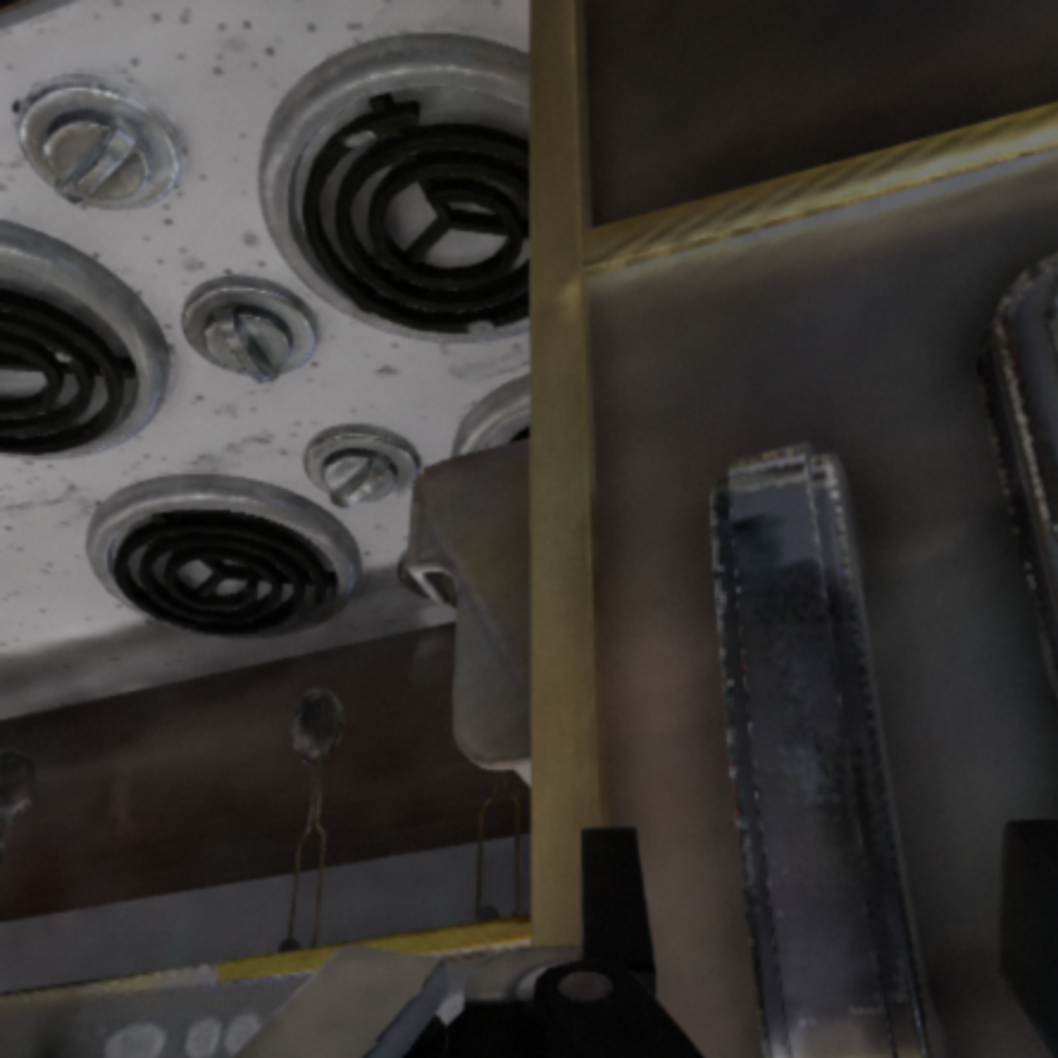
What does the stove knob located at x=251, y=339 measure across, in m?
about 0.035 meters

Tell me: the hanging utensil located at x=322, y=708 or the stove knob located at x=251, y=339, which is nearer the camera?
the stove knob

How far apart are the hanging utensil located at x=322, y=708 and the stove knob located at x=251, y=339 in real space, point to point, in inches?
about 8.2 inches

